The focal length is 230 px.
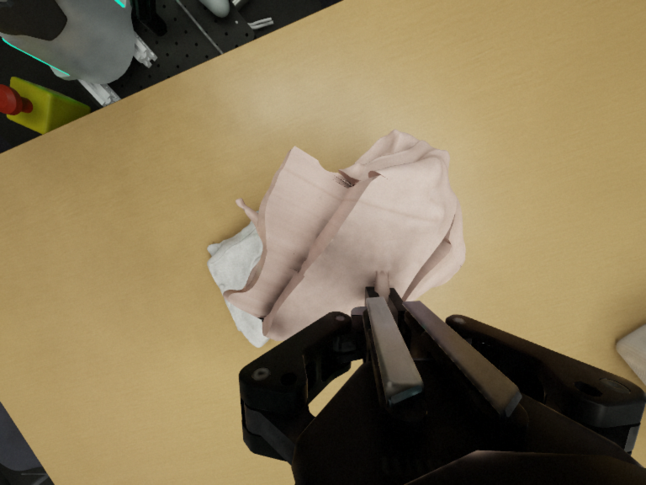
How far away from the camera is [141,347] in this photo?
444 millimetres

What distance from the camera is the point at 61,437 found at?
0.50m

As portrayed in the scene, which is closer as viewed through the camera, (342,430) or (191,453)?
(342,430)

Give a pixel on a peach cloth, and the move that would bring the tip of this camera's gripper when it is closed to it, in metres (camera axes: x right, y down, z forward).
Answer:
(325, 258), offset (-0.038, -0.031, -0.008)

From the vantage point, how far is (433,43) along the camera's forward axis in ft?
1.05

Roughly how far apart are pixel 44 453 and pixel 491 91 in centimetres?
110.9

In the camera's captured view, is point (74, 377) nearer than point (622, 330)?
No

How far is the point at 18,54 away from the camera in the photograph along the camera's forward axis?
0.44 meters

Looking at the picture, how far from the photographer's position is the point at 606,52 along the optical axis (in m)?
0.31

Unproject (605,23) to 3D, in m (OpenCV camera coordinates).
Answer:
(0.368, -0.286, 0.302)

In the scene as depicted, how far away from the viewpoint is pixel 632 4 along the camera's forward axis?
29.7cm

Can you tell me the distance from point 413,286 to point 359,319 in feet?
0.27

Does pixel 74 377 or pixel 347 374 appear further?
pixel 74 377

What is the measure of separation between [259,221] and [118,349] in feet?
1.59

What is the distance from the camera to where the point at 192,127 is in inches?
14.23

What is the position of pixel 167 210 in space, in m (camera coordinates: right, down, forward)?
(-0.261, -0.054, 0.389)

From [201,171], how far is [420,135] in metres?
0.34

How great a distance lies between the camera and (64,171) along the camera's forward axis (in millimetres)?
389
